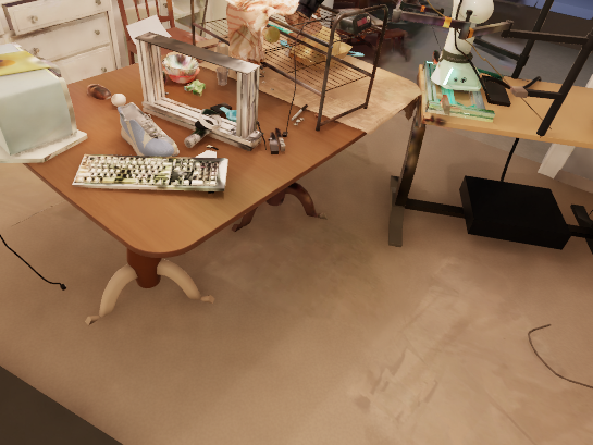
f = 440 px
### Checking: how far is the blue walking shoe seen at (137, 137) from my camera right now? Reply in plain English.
Estimated at 1.40 m.

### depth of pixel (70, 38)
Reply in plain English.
Maybe 2.72 m.

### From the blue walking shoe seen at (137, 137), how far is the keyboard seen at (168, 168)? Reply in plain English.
~0.17 m

